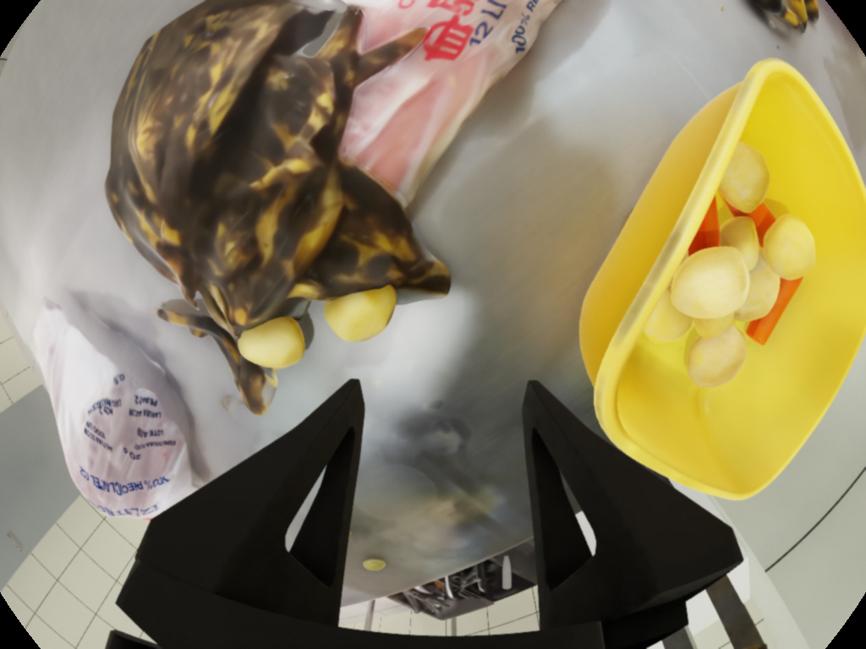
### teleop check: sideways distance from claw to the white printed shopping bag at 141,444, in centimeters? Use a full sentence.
Relative to the jaws, the side-to-side position of the white printed shopping bag at 141,444 is 21.5 cm left.

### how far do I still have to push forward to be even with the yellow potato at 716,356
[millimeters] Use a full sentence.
The remaining forward travel before the fingers are even with the yellow potato at 716,356 is 64 mm.

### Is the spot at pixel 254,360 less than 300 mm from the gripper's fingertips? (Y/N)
Y.

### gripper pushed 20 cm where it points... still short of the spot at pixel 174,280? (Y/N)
N.

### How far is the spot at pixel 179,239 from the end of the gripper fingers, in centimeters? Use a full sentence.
The Euclidean distance from the gripper fingertips to the spot at pixel 179,239 is 16.0 cm.

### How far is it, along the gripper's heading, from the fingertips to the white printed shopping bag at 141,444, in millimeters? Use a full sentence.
The forward offset of the white printed shopping bag at 141,444 from the gripper's fingertips along the gripper's pointing direction is 16 mm.

